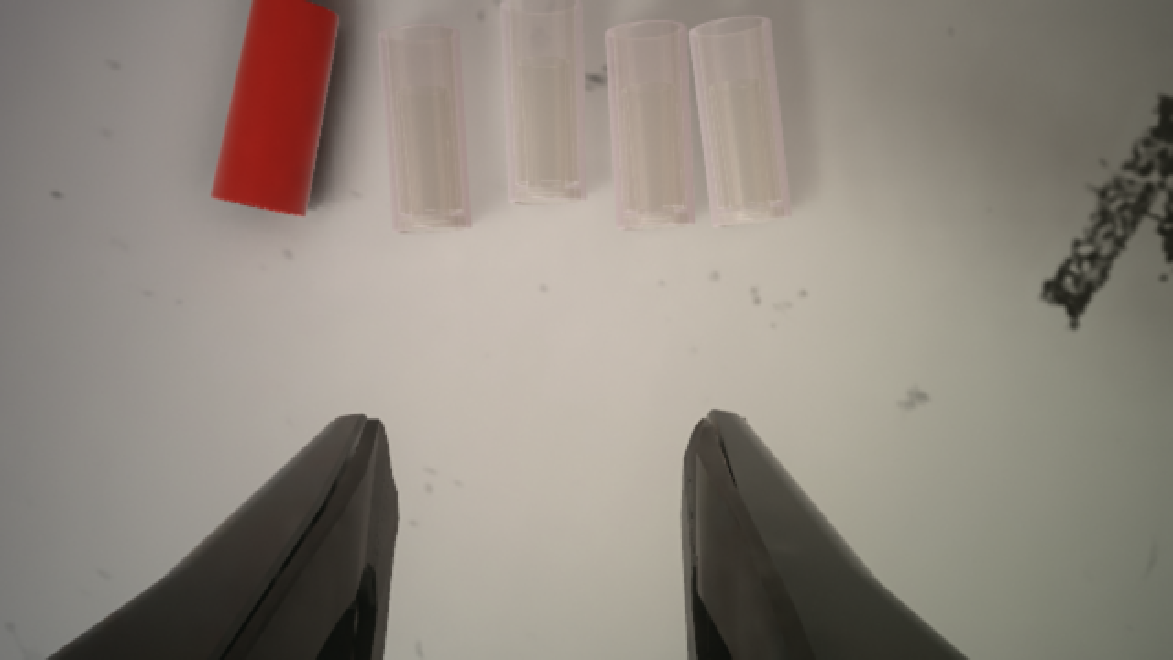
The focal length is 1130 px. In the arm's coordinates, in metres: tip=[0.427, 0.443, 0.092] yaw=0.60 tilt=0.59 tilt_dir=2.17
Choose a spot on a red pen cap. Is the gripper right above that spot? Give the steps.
Red pen cap: at (290, 81)
Spot straight below the gripper: (563, 377)
Error right in the picture: about -0.048 m
Error up in the picture: about 0.054 m
Picture right, in the arm's axes = (cos(yaw), sin(yaw)) = (cos(0.60), sin(0.60)) = (0.825, 0.565)
Picture up, in the arm's axes = (-sin(yaw), cos(yaw)) = (-0.565, 0.825)
Move = error right * picture right + error up * picture up = -0.048 * (0.825, 0.565) + 0.054 * (-0.565, 0.825) = (-0.070, 0.017) m
Target = tip + move = (0.427, 0.443) + (-0.070, 0.017) = (0.357, 0.460) m
Length of the move = sqrt((-0.070)^2 + 0.017^2) = 0.072 m
Lined up (within 0.02 m)? 0.072 >= 0.02, so no
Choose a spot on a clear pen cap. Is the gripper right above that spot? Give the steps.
Clear pen cap: at (640, 83)
Spot straight below the gripper: (563, 377)
Error right in the picture: about 0.014 m
Error up in the picture: about 0.054 m
Picture right, in the arm's axes = (cos(yaw), sin(yaw)) = (cos(0.60), sin(0.60)) = (0.825, 0.565)
Picture up, in the arm's axes = (-sin(yaw), cos(yaw)) = (-0.565, 0.825)
Move = error right * picture right + error up * picture up = 0.014 * (0.825, 0.565) + 0.054 * (-0.565, 0.825) = (-0.019, 0.052) m
Target = tip + move = (0.427, 0.443) + (-0.019, 0.052) = (0.408, 0.495) m
Length of the move = sqrt((-0.019)^2 + 0.052^2) = 0.055 m
Lined up (within 0.02 m)? 0.055 >= 0.02, so no
